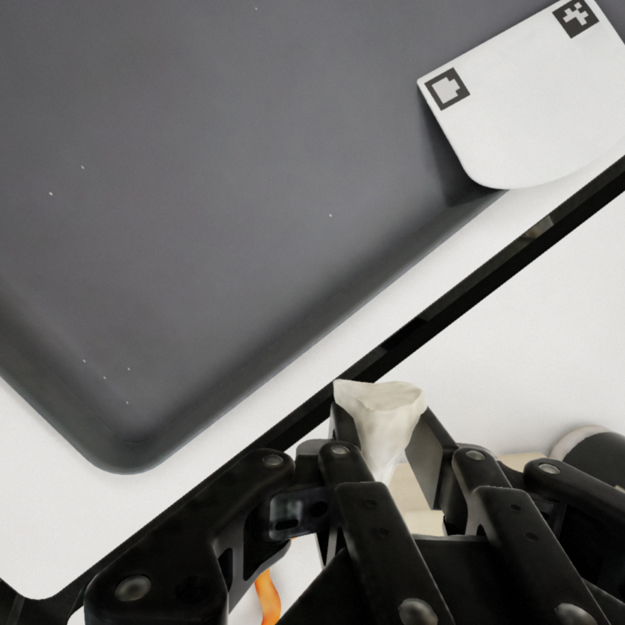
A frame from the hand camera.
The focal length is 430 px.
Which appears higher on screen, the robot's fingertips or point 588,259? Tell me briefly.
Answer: Point 588,259 is higher in the camera image.
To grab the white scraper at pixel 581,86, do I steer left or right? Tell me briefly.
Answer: The answer is right.
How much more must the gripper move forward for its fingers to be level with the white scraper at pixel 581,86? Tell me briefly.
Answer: That'd be 122 millimeters.
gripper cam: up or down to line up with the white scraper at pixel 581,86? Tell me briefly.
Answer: Nudge it up.
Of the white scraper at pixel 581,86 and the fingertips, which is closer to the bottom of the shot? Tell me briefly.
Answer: The fingertips are closer to the bottom edge than the white scraper at pixel 581,86.
